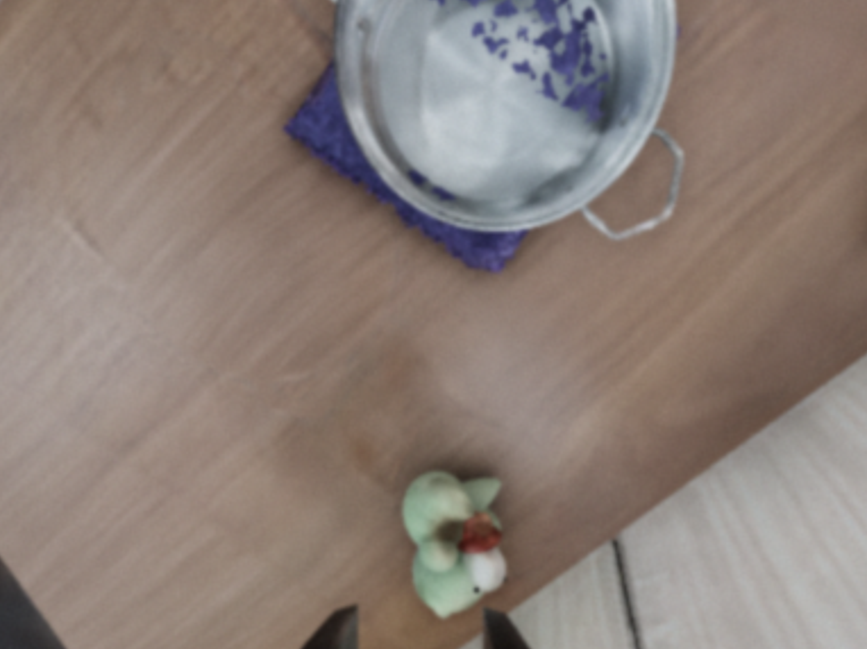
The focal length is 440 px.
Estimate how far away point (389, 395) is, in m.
0.21
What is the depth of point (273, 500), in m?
0.22
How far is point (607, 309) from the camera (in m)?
0.20
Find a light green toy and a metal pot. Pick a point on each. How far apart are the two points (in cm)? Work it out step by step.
Light green toy: at (445, 557), depth ≈ 18.9 cm
Metal pot: at (411, 87), depth ≈ 16.4 cm
Gap across the image ≈ 18.6 cm
Depth gap = 18.9 - 16.4 = 2.5 cm
Distance = √(gap across the image² + depth gap²) = √(18.6² + 2.5²) = 18.8 cm
